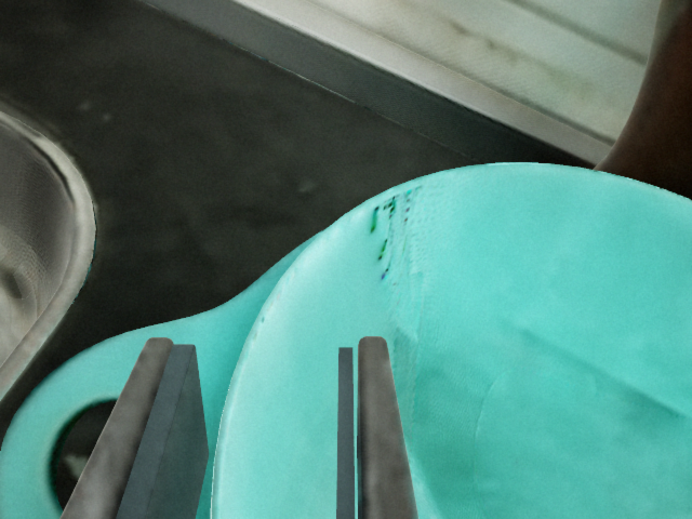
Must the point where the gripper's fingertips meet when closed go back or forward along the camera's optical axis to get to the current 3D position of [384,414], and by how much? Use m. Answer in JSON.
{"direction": "back", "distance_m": 0.020}

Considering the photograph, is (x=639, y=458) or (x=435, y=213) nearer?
(x=435, y=213)

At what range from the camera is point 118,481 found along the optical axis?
8.2 cm

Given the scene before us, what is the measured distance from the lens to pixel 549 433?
275mm

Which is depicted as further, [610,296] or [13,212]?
[13,212]

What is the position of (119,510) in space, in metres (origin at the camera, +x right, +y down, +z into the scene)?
(-0.024, 0.027, 0.079)

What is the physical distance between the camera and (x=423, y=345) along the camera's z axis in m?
0.253

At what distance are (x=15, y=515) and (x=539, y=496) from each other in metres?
0.187

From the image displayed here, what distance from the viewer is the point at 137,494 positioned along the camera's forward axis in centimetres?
8.1

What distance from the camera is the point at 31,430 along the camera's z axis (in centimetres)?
15.3

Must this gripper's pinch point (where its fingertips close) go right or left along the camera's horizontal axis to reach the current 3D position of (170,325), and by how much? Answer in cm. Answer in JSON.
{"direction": "left", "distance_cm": 3.0}

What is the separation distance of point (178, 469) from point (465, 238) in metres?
0.157

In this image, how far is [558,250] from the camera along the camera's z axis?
25.1 cm

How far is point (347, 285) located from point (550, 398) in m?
0.106

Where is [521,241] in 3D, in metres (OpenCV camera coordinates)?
(0.058, -0.006, 0.246)

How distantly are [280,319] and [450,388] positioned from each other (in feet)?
0.340

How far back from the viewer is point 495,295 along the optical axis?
0.256 metres

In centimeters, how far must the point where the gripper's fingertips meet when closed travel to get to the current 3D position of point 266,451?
8.7

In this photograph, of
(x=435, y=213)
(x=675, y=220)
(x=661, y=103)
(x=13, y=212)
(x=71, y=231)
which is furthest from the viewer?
(x=13, y=212)

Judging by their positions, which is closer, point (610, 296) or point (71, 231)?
point (610, 296)

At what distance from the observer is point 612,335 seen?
266mm

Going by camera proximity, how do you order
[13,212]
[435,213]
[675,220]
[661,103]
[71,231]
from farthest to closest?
[13,212] > [71,231] > [661,103] > [675,220] > [435,213]

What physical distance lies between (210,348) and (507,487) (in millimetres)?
143

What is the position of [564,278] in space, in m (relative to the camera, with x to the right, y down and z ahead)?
(0.075, 0.006, 0.257)

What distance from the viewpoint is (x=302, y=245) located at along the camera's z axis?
0.657ft

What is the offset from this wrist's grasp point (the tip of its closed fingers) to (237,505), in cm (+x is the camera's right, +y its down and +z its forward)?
(-1.3, 3.4, 5.5)

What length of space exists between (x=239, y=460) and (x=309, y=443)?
5.7cm
